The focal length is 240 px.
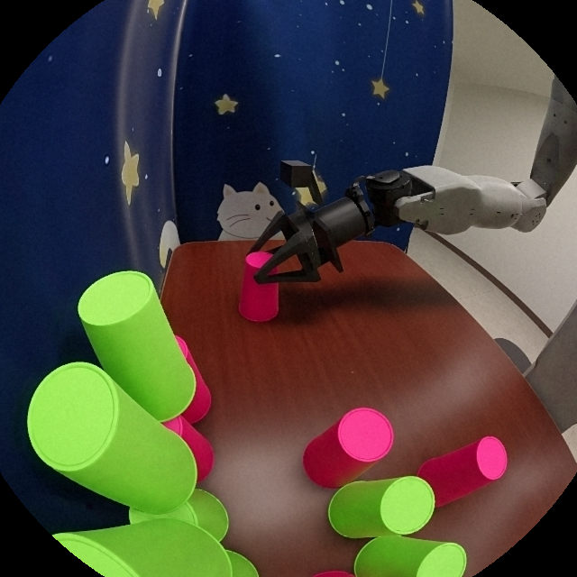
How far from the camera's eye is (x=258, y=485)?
0.156 m

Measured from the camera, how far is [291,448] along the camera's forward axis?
19.0 cm

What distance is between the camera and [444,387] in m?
0.258

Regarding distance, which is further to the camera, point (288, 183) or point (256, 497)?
point (288, 183)

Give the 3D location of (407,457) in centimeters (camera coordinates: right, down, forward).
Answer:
(12.7, 17.9, 18.2)

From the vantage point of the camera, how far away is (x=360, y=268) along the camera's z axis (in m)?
0.492

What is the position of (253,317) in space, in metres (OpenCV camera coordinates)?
(-0.048, 0.041, 0.324)

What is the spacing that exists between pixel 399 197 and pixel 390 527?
33.2 cm

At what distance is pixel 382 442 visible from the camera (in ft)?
0.421

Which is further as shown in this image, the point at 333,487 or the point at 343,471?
the point at 333,487

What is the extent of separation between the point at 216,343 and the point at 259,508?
0.199 m

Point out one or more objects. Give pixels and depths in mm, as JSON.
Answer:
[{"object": "pink cup", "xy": [252, 299], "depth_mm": 309}, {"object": "green cup", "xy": [407, 514], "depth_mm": 83}]

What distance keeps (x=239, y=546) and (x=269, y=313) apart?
11.12 inches

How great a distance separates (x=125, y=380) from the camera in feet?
0.311

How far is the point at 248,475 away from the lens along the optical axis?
16.3cm

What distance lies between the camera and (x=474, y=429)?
200mm

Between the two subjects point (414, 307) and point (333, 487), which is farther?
point (414, 307)

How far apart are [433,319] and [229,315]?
1.169 ft
